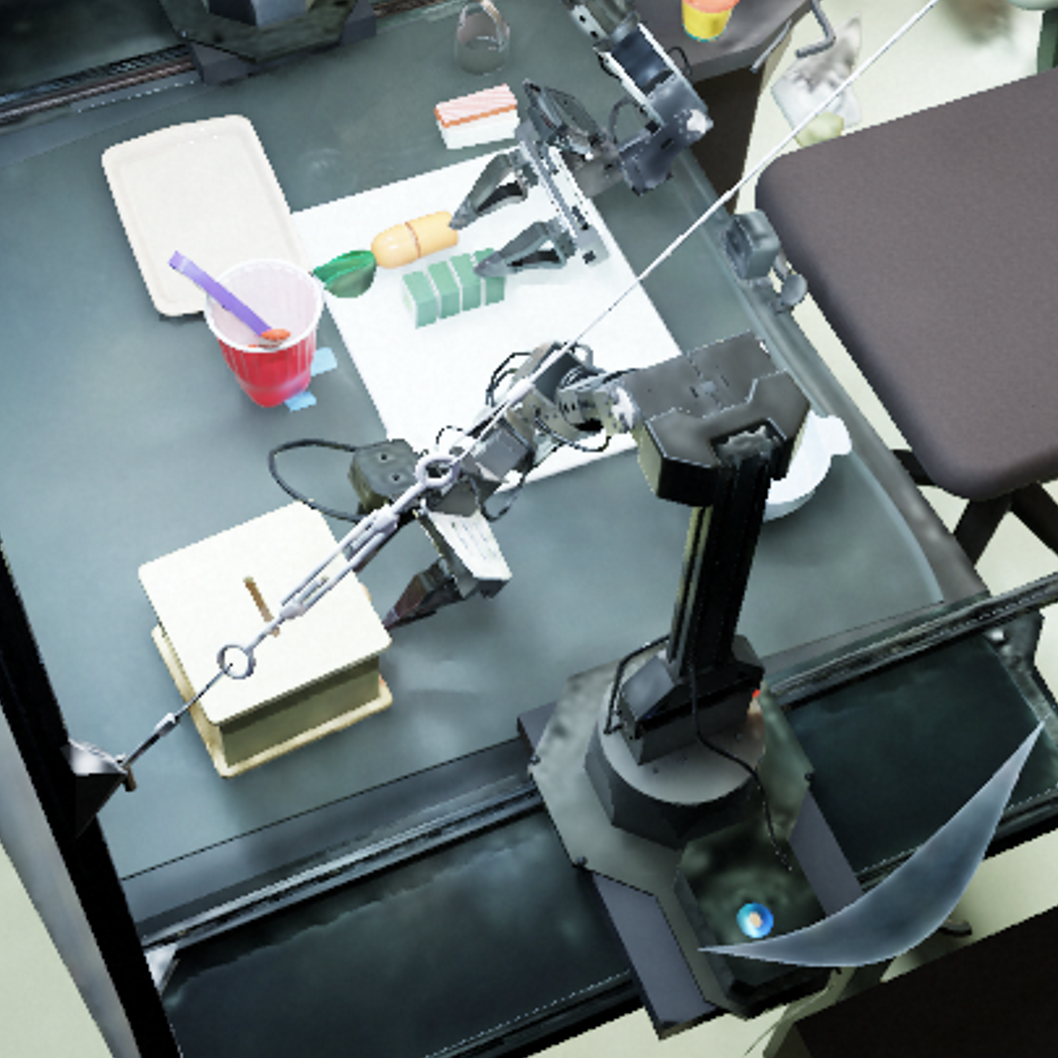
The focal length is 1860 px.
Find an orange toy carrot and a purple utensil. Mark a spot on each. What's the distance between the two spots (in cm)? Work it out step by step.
Orange toy carrot: at (393, 254), depth ≈ 170.3 cm
Purple utensil: at (241, 317), depth ≈ 157.8 cm
Gap in the image plane ≈ 14.1 cm
Depth gap = 170.3 - 157.8 = 12.5 cm
Total distance = sqrt(gap in the image plane^2 + depth gap^2) = sqrt(14.1^2 + 12.5^2) = 18.8 cm
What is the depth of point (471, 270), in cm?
168.8
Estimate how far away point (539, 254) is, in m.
1.654
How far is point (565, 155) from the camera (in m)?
1.629
